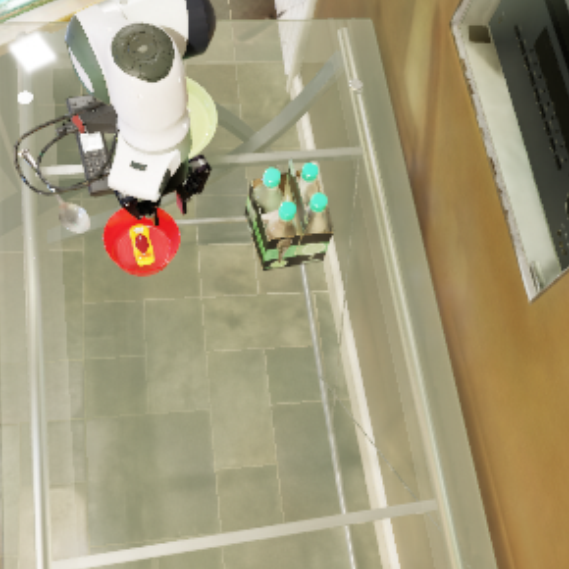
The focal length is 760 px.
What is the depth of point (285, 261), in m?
1.261
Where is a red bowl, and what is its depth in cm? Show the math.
Position in the image: (171, 240)
Opposite edges: (104, 242), (180, 242)
Span in pixels = 180 − 104 = 76 px
True span ≈ 11.9 cm
Distance from the camera = focal length × true span ÷ span in pixels = 760 × 11.9 ÷ 76 = 119.0 cm
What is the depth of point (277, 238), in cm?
117.2
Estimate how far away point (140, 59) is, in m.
0.825
